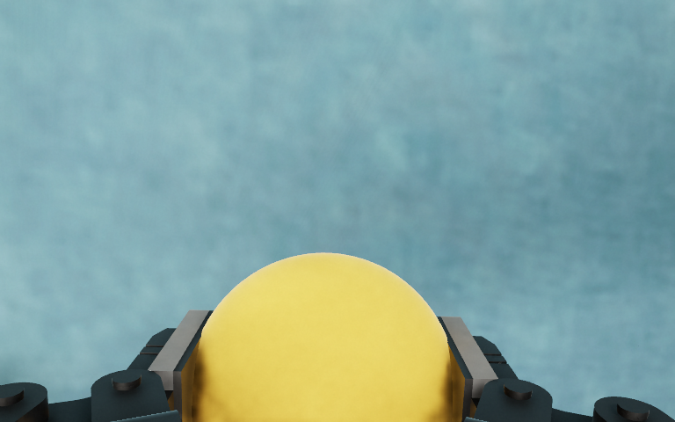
**How far away does the surface at (252,311) sit from the point where this was shot?**
0.119 metres.

**Give me the range from the camera to the surface at (187,278).**
0.224 metres.

**How far would I have to move to get from the surface at (441,69) to the surface at (187,278) in a straight line?**
0.123 metres.

**Tell me the distance from the viewpoint to the surface at (441,69).**
0.211 metres.

**I want to know how far the surface at (230,2) is from the camera.**
0.205 metres.

